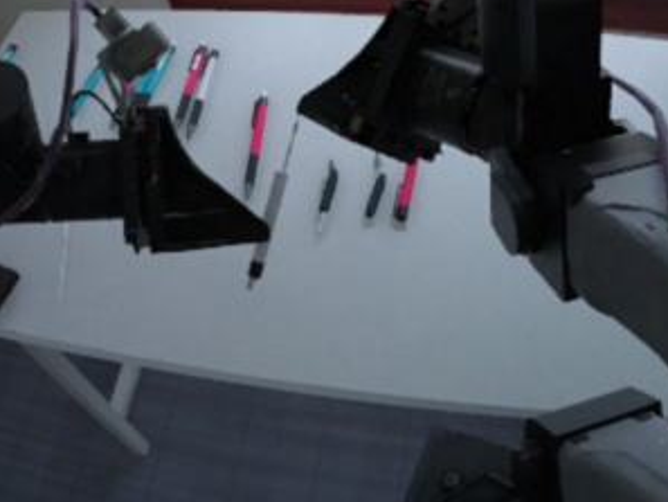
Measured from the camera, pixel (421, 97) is 412 mm away.
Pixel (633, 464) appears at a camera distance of 314 mm.
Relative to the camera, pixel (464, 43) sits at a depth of 452 mm.
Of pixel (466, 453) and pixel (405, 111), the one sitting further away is pixel (466, 453).
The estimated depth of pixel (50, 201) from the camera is 456 mm.
